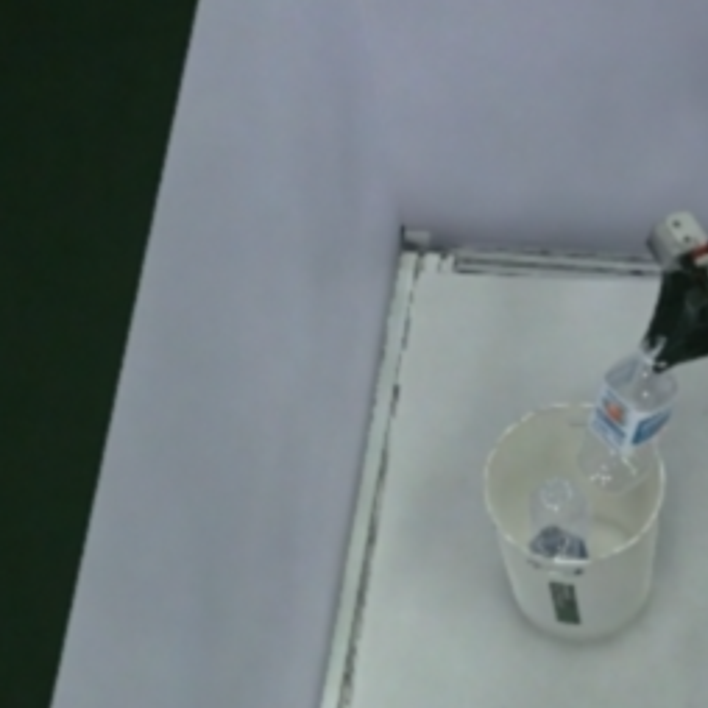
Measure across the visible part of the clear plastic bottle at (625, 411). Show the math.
Actual size ≈ 7.4 cm
Opposite edges: (596, 400), (665, 427)
Size in the image = sqrt((665 - 596)^2 + (427 - 400)^2) = 74 px
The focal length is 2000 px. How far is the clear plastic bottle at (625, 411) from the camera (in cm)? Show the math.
Depth = focal length * actual size / size in the image = 2000 * 7.4 / 74 = 200.0 cm
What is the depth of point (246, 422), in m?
1.801
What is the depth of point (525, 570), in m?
2.159
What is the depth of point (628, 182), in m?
2.484
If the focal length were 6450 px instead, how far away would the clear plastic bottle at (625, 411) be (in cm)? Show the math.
Depth = focal length * actual size / size in the image = 6450 * 7.4 / 74 = 645.0 cm
